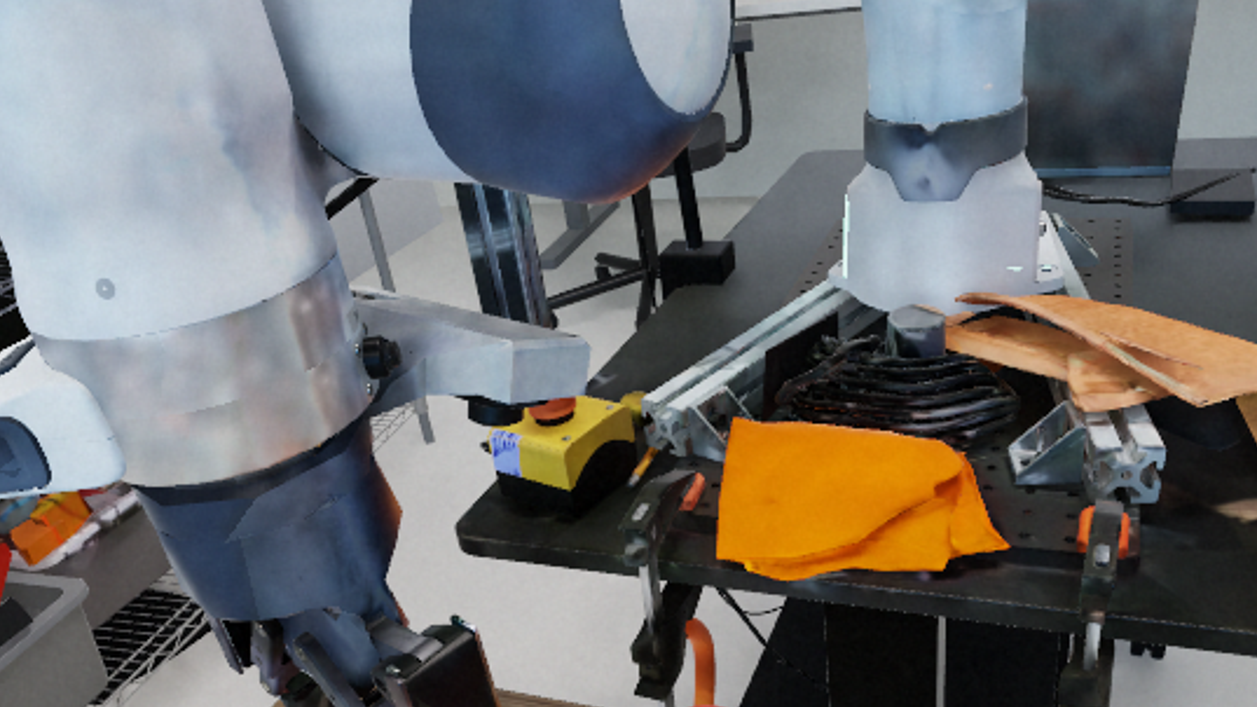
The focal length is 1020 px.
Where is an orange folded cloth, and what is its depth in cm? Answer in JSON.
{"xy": [797, 504], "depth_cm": 65.1}
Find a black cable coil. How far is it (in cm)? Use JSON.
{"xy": [822, 375], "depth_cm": 70.9}
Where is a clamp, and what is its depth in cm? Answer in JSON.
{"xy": [661, 654], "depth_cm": 67.0}
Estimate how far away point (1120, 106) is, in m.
1.134
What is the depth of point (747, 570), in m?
0.623
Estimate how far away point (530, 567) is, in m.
1.912
